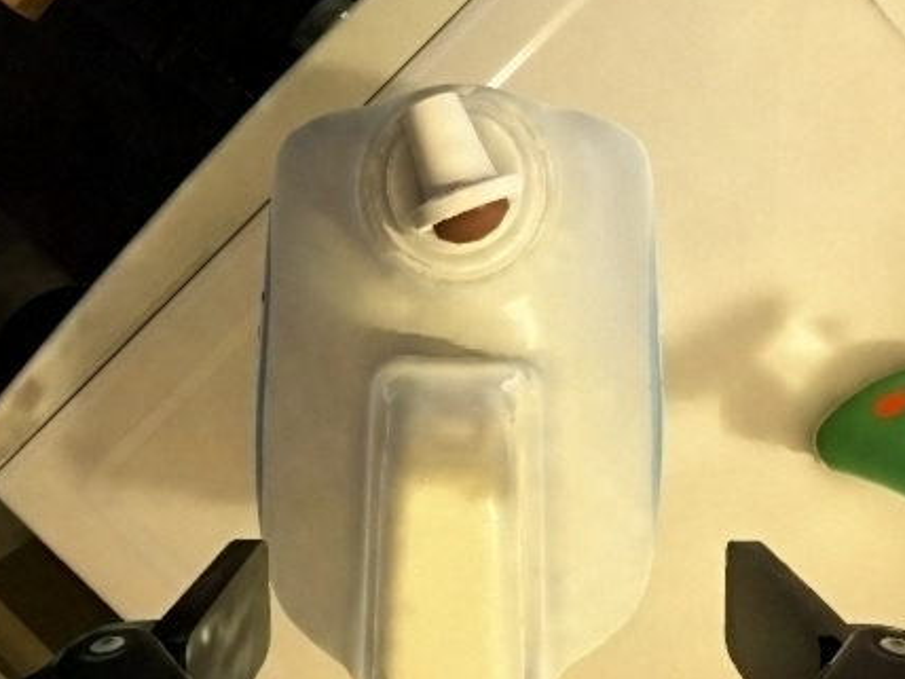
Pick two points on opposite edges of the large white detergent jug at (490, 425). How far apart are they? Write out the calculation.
Real size ≈ 15.0 cm
Opposite edges: (253, 425), (663, 425)
Size in pixels = 663 − 253 = 410 px
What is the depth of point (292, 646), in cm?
45.0
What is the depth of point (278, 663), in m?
0.45
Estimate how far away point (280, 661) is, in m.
0.45
